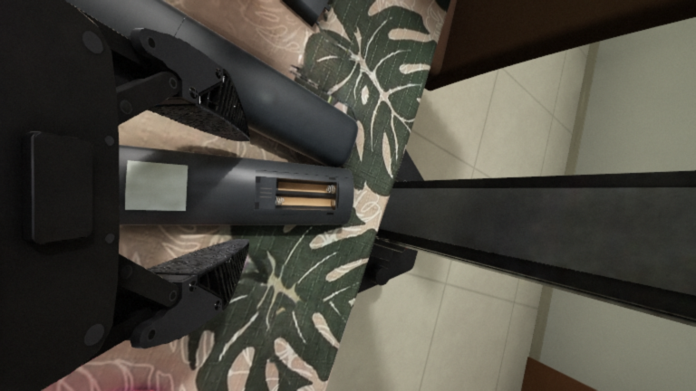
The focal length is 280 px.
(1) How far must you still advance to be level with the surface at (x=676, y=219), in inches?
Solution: 4.6 in in the pointing direction.
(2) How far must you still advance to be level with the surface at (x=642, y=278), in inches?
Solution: 4.7 in in the pointing direction.
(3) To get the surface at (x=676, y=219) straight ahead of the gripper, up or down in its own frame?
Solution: It's down.
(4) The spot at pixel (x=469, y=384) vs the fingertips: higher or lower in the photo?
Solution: In the photo, the spot at pixel (x=469, y=384) appears lower than the fingertips.
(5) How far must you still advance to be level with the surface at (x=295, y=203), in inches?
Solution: 0.7 in in the pointing direction.
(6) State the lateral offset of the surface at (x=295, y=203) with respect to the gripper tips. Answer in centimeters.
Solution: About 3.0 cm right, I think.
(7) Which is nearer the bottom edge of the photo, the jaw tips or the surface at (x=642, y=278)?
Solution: The surface at (x=642, y=278) is nearer the bottom of the photo than the jaw tips.
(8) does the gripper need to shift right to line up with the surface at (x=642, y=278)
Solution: Yes
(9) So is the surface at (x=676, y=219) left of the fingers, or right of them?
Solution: My answer: right.
